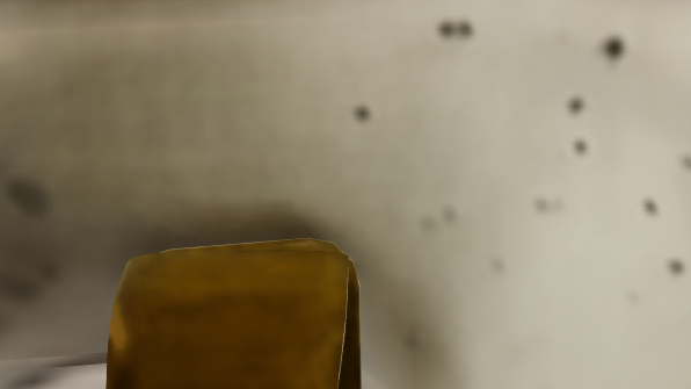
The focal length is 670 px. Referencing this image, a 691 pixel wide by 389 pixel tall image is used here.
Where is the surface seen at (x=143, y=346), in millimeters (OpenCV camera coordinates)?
(-26, 20, 87)

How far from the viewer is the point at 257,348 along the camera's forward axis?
8.6cm

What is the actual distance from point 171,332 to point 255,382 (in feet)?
0.044

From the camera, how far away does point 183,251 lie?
0.101 m

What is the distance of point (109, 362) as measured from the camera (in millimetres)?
86

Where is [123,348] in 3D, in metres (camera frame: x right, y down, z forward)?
(-0.029, 0.020, 0.087)

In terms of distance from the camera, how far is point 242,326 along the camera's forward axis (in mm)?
88

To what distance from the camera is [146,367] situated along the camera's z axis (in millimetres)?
85

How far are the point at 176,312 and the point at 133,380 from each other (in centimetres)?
1.0

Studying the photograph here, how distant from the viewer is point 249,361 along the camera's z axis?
8.5 centimetres

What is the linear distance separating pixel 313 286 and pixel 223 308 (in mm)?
13

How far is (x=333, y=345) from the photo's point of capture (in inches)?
3.44

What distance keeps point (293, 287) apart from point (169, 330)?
0.057 ft

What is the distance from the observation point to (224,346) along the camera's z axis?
0.283 feet

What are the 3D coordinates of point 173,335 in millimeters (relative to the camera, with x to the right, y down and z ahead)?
(-23, 18, 87)

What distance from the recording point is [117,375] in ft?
0.278
